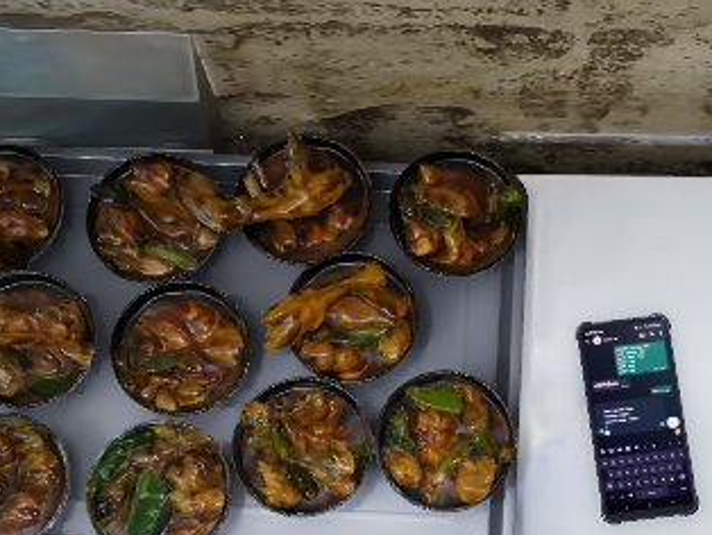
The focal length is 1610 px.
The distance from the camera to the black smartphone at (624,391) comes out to 128 centimeters.
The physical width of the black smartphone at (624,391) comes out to 8 centimeters.
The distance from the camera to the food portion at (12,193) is 128 centimeters.
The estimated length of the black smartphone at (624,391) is 16 centimeters.
